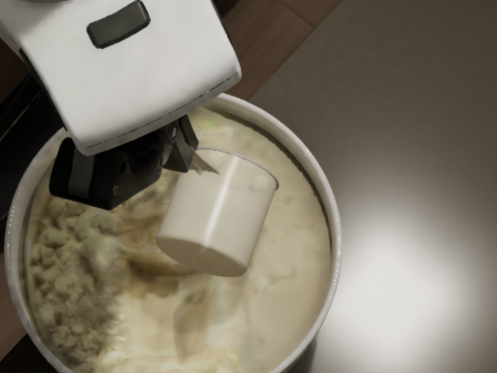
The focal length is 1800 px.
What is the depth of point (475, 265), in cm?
93.8
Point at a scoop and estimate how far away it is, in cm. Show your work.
Position in the image: (197, 231)
Edges: (170, 197), (262, 226)
Apparent size = √((262 - 170)² + (226 - 197)²) = 96 px
Physical size ≈ 4.5 cm
Depth = focal length · physical size / apparent size = 1800 · 4.5 / 96 = 84.4 cm
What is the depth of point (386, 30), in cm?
98.2
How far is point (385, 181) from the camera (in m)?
0.95
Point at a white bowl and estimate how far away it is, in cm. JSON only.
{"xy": [337, 257], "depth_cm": 86.7}
